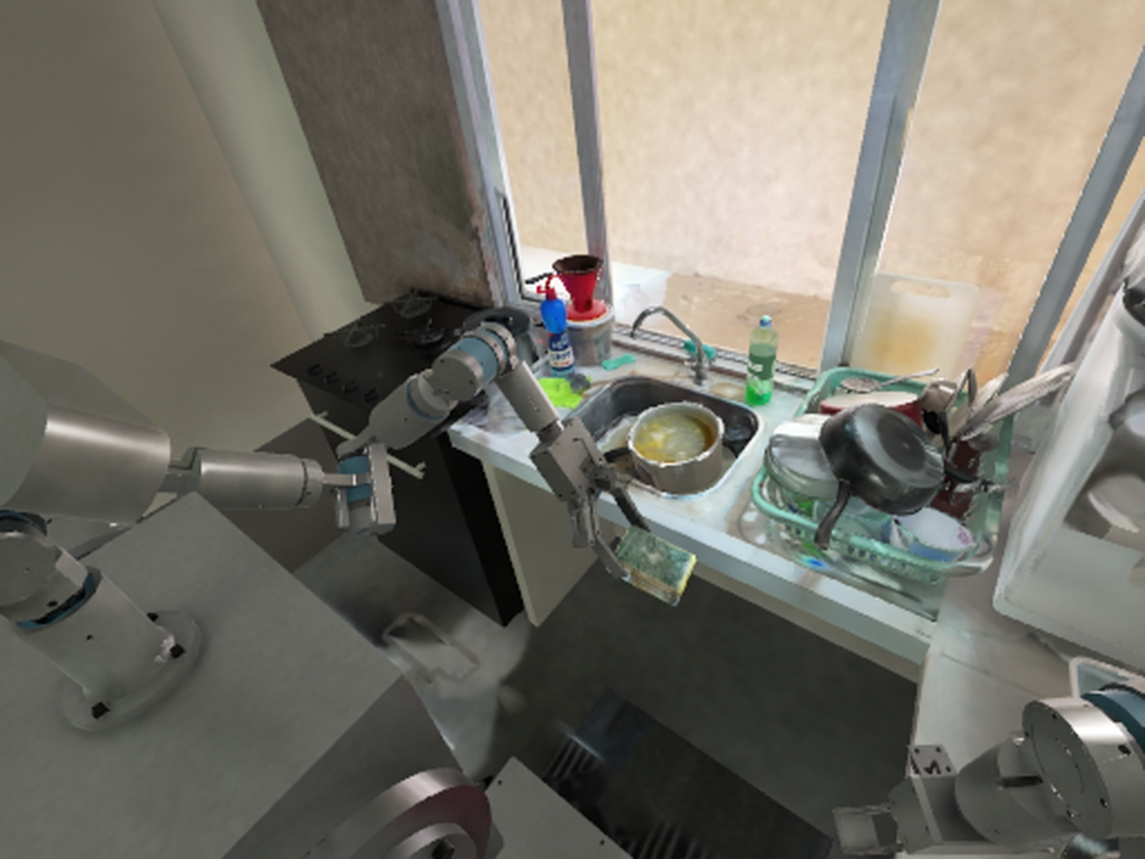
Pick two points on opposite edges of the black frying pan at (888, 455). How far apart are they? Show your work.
Physical span ≈ 16.8 cm
Opposite edges: (834, 475), (943, 480)
Apparent span = √((943 - 834)² + (480 - 475)²) = 109 px
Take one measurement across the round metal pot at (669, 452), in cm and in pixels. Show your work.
Physical span ≈ 24.1 cm
Opposite edges: (615, 447), (722, 447)
Apparent span = 722 - 615 = 107 px
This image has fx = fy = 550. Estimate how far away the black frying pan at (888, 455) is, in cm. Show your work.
Distance = focal length · physical span / apparent span = 550 · 16.8 / 109 = 84.8 cm
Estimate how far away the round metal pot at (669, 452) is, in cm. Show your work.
Distance = focal length · physical span / apparent span = 550 · 24.1 / 107 = 123.9 cm
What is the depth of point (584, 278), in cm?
141.9
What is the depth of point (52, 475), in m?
0.198
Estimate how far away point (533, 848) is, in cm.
117.8
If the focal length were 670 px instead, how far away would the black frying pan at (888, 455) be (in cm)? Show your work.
Distance = focal length · physical span / apparent span = 670 · 16.8 / 109 = 103.3 cm
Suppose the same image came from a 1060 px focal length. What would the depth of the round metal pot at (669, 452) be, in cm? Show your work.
Distance = focal length · physical span / apparent span = 1060 · 24.1 / 107 = 238.7 cm
